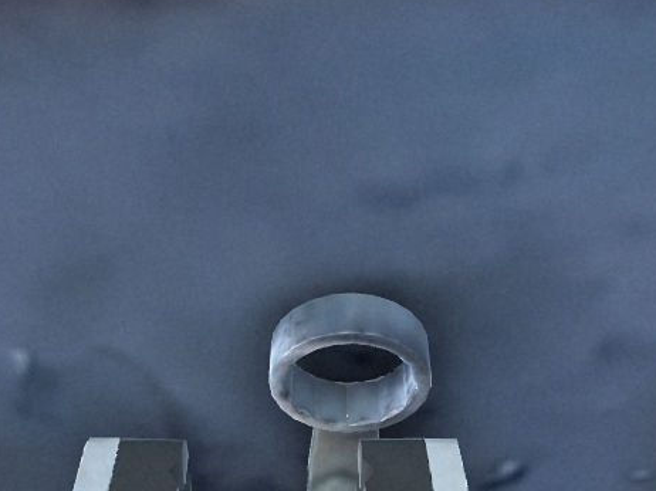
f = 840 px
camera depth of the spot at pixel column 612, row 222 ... 5 inches.
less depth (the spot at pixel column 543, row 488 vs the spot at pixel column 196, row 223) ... The spot at pixel column 196, row 223.
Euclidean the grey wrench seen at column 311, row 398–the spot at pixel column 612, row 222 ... 2 inches.
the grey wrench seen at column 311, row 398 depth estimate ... 5 inches.
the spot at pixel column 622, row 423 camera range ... 6 inches.
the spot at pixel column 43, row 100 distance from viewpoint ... 4 inches.
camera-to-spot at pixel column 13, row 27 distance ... 4 inches.
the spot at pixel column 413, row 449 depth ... 5 inches.
